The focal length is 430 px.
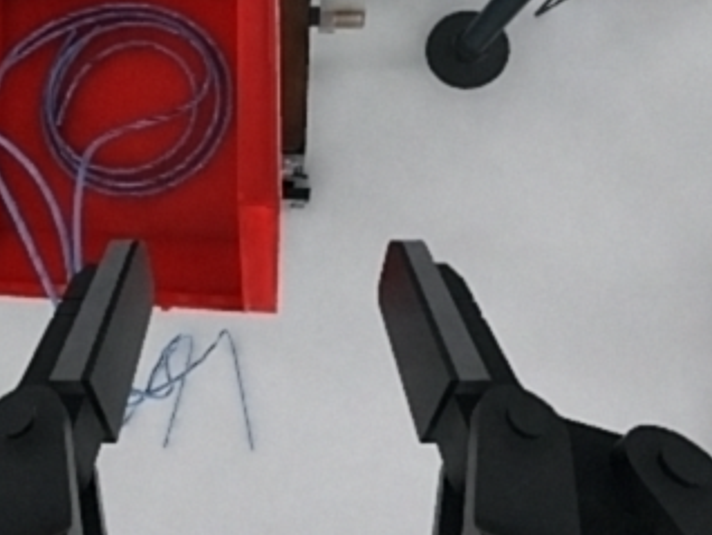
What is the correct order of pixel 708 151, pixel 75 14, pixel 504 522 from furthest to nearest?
pixel 708 151, pixel 75 14, pixel 504 522

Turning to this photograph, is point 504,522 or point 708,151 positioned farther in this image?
point 708,151

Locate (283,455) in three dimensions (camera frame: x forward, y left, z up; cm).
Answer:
(58.9, 11.1, -23.9)

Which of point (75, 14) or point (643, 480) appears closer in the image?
point (643, 480)

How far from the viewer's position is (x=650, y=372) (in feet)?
2.172

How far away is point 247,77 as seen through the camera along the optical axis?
139mm

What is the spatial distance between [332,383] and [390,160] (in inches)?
12.16

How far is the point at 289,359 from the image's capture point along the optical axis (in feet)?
1.917

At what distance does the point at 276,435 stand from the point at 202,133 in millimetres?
446

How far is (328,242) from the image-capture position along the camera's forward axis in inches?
23.03

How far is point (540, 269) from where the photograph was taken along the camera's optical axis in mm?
634

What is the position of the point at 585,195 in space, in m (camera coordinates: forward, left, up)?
(0.640, -0.279, 0.104)

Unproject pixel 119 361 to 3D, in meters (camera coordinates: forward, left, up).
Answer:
(0.078, 0.047, -0.018)

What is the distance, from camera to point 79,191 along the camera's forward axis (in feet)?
0.540

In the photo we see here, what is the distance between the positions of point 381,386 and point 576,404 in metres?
0.241

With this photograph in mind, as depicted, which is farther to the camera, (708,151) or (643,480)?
(708,151)

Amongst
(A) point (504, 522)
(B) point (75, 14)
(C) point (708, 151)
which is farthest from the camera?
(C) point (708, 151)

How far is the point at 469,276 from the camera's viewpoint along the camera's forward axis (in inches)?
24.37

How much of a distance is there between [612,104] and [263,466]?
66.6 centimetres

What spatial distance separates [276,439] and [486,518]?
57.2cm

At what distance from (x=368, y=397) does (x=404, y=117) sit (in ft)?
1.236

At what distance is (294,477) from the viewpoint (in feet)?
1.945

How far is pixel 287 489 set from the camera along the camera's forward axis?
59.2cm
